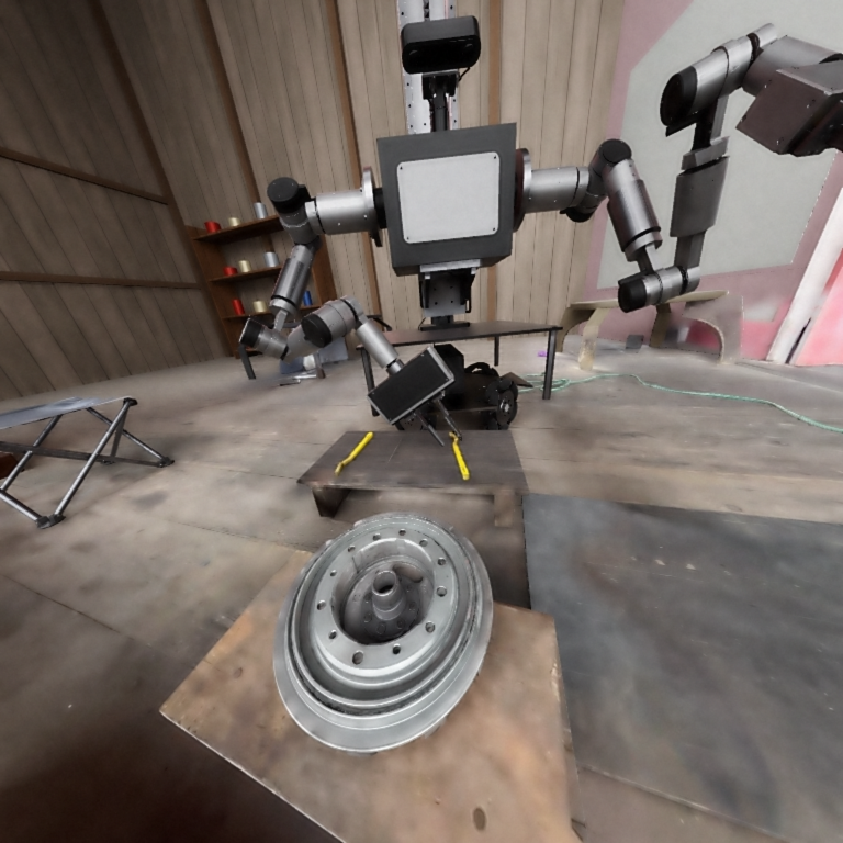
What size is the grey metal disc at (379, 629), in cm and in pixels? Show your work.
Actual size ≈ 19.2 cm
Opposite edges: (298, 572), (467, 691)
Apparent size = √((467 − 298)² + (691 − 572)²) = 207 px
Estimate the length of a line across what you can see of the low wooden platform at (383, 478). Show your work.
Actual size ≈ 44.8 cm
Opposite edges: (298, 478), (525, 478)
Apparent size = 525 − 298 = 227 px
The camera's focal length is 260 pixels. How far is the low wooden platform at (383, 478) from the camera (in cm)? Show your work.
Depth = focal length × actual size / apparent size = 260 × 44.8 / 227 = 51.3 cm
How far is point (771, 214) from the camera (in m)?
1.18
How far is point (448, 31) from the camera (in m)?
0.48
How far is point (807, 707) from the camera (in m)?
0.24
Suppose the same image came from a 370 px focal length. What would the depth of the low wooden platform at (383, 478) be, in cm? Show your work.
Depth = focal length × actual size / apparent size = 370 × 44.8 / 227 = 73.0 cm
